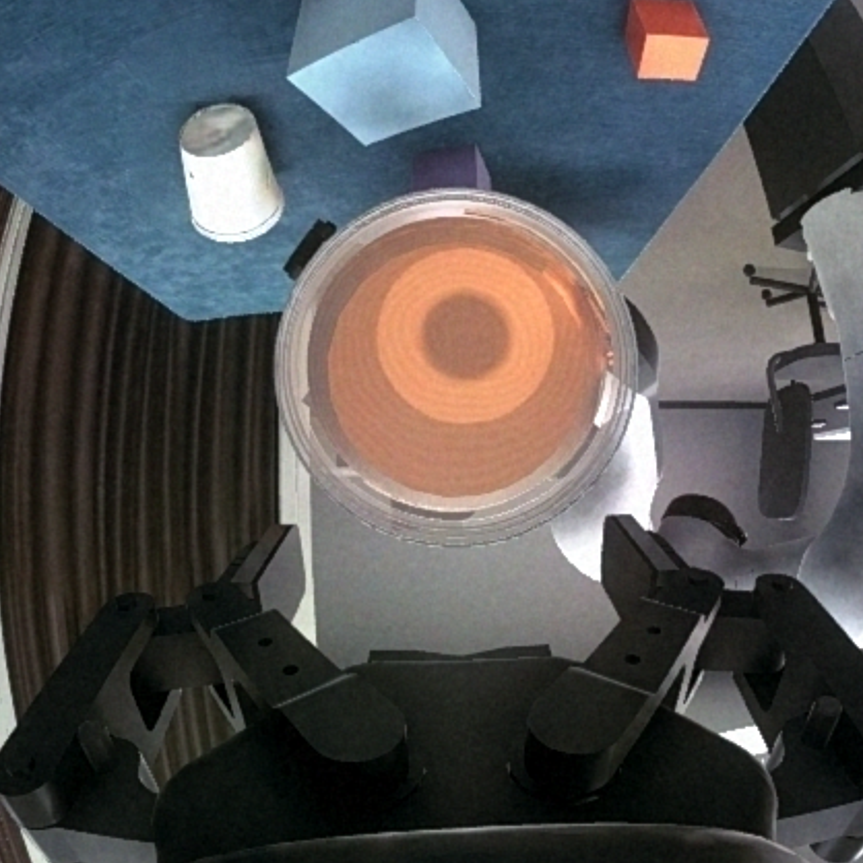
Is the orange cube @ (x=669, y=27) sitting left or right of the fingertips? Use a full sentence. From the hand's current position, the orange cube @ (x=669, y=27) is to the right.
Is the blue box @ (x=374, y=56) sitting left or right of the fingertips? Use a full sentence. From the hand's current position, the blue box @ (x=374, y=56) is to the left.
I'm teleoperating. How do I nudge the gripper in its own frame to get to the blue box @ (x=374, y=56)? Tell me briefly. You'd move 3.2 cm left, 18.5 cm up and 9.3 cm forward.
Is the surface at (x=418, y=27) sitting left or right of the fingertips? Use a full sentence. From the hand's current position, the surface at (x=418, y=27) is to the left.
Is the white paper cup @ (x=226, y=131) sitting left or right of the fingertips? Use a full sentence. From the hand's current position, the white paper cup @ (x=226, y=131) is to the left.
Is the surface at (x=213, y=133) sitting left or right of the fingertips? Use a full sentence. From the hand's current position, the surface at (x=213, y=133) is to the left.
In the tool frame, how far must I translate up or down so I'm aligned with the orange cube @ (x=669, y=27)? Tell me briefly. You'd move 22.6 cm up.
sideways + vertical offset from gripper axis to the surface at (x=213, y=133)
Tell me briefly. Move 14.9 cm left and 19.0 cm up.
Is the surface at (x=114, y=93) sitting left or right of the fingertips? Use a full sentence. From the hand's current position, the surface at (x=114, y=93) is to the left.
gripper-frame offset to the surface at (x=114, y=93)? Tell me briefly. You'd move 21.5 cm left, 22.6 cm up and 16.4 cm forward.
